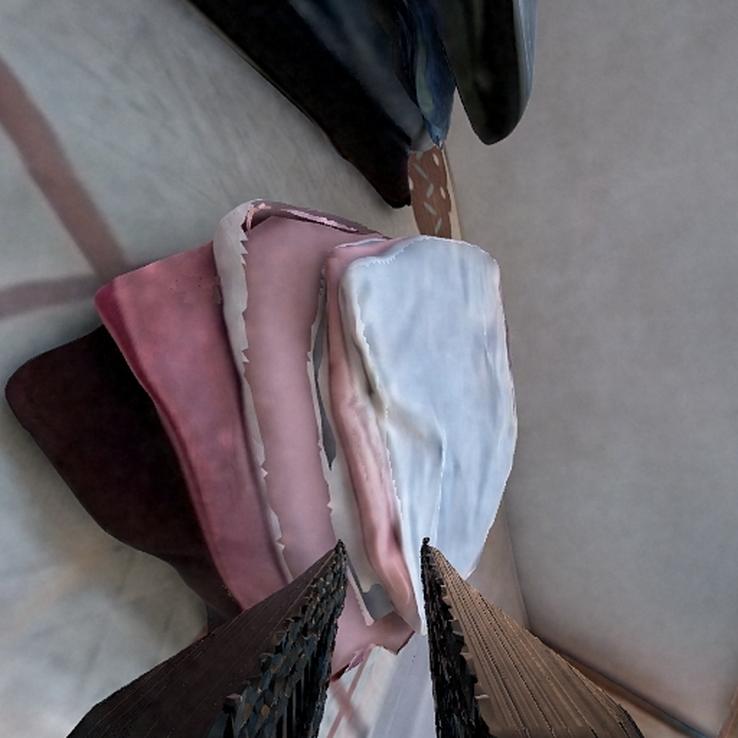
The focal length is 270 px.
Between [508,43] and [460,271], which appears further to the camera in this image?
[460,271]

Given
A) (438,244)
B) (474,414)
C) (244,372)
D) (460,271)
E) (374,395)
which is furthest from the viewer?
(474,414)

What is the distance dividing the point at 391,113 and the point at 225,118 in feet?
0.420

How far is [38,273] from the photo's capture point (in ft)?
0.352

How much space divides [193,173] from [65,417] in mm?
115

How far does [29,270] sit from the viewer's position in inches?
4.17

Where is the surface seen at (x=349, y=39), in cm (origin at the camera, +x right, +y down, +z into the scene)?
(-0.8, -20.9, 14.3)

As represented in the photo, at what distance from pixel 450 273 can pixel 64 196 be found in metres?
0.181

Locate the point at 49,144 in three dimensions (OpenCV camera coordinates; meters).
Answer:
(-0.110, -0.083, 0.103)

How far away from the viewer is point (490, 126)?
139mm

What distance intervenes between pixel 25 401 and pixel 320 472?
3.83 inches

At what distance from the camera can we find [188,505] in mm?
114

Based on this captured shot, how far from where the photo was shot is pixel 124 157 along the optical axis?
0.116 meters

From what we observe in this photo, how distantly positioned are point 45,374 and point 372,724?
38.4cm

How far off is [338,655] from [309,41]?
32.7 centimetres

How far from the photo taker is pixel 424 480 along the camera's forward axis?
15.3cm

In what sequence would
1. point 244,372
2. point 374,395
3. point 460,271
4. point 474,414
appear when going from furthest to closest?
point 474,414 → point 460,271 → point 374,395 → point 244,372

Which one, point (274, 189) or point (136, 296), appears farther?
point (274, 189)

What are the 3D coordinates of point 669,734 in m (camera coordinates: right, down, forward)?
(0.767, 0.887, 0.686)

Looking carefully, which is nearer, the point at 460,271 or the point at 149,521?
the point at 149,521

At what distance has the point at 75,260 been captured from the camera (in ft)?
0.368

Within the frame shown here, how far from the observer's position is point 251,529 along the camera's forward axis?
0.114m

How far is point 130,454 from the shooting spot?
0.358 feet
